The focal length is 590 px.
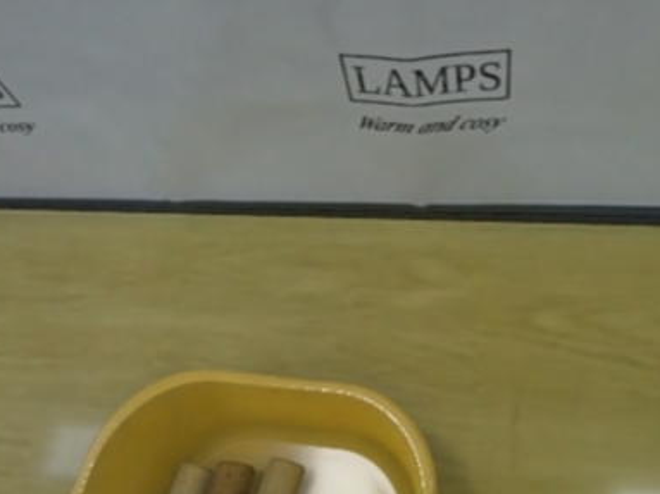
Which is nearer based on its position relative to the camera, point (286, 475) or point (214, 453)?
point (286, 475)

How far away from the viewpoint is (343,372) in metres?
0.362

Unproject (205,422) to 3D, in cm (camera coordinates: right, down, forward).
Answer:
(-6.6, 9.7, 34.5)

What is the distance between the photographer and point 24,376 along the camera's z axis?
415 mm

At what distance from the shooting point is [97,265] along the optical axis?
1.471 feet

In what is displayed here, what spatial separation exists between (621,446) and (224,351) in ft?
0.788

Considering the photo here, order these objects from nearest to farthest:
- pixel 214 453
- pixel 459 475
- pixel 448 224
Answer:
pixel 459 475 < pixel 214 453 < pixel 448 224

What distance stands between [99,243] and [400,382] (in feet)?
0.809

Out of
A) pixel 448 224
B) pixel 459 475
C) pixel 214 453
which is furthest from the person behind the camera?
pixel 448 224

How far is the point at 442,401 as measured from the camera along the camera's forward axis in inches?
13.32

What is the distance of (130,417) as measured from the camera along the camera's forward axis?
311 millimetres

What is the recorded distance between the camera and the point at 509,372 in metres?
0.337

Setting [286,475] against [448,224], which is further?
[448,224]

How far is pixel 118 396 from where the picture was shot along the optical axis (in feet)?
1.284

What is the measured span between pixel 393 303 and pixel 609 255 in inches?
5.55

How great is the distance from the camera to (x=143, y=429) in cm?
32.2

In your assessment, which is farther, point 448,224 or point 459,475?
point 448,224

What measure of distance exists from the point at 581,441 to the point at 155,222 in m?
0.324

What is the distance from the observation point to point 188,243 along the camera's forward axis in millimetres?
440

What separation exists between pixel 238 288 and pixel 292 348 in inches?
2.38

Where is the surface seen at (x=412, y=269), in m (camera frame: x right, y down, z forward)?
(0.056, 0.015, 0.386)

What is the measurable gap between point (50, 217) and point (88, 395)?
154 mm

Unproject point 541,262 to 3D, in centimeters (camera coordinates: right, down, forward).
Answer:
(13.7, 1.0, 36.6)
